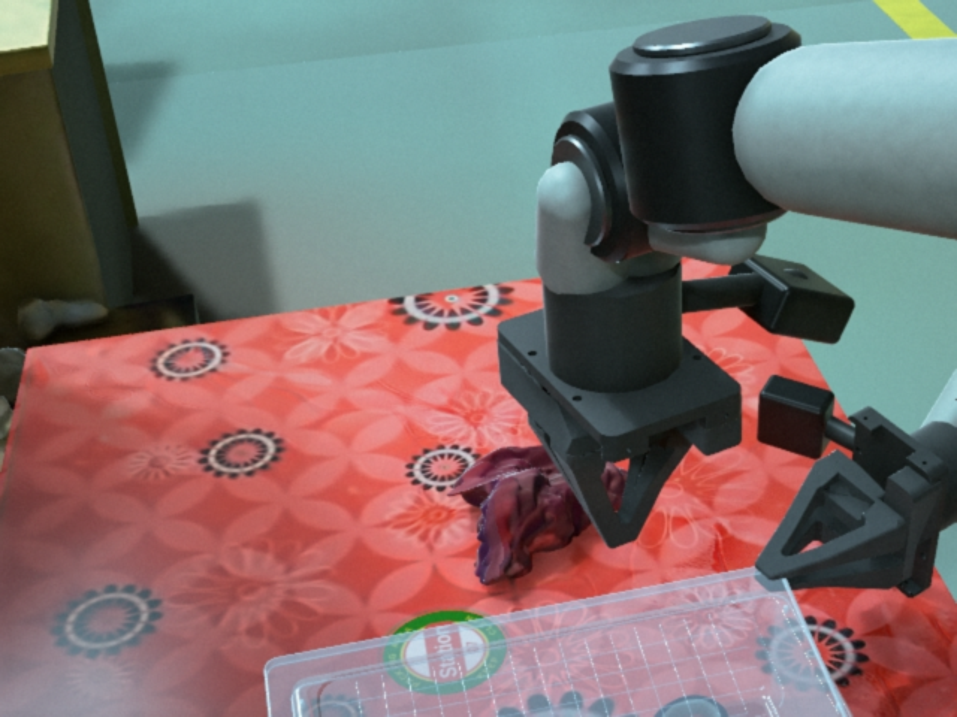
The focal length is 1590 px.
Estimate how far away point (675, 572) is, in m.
1.013
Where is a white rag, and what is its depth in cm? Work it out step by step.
Location: (62, 315)
Opposite edges: (17, 319), (104, 319)
Size in the image = 104 - 17 = 87 px
True size ≈ 12.0 cm
Depth = focal length · true size / size in the image = 1590 · 12.0 / 87 = 219.3 cm
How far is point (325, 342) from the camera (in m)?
1.290
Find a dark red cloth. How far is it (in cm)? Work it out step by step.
Location: (519, 519)
Opposite edges: (476, 461), (536, 552)
Size in the image = √((536 - 476)² + (552 - 461)²) = 109 px
True size ≈ 7.6 cm
Depth = focal length · true size / size in the image = 1590 · 7.6 / 109 = 110.9 cm
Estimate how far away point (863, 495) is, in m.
0.880
